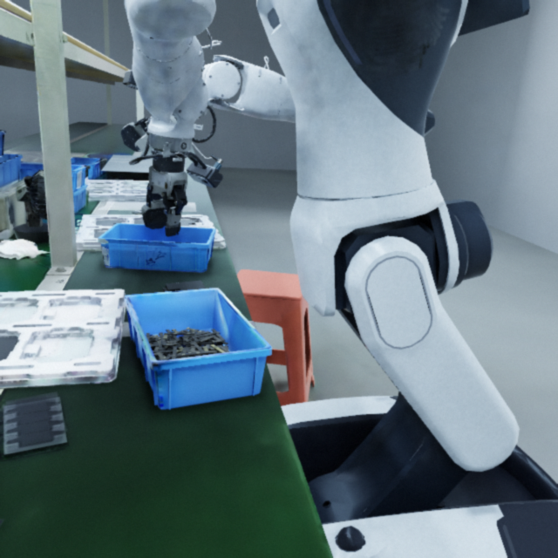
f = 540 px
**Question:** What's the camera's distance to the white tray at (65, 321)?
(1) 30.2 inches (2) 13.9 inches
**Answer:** 1

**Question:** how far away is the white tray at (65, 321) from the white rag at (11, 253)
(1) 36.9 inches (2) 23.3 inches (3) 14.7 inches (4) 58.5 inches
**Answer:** 3

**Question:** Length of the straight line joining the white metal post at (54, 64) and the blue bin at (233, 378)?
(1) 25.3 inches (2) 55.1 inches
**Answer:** 1

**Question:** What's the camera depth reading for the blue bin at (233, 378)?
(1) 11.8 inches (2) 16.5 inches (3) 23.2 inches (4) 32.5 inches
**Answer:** 3

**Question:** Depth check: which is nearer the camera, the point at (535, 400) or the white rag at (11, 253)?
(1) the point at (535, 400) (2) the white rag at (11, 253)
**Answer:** 2

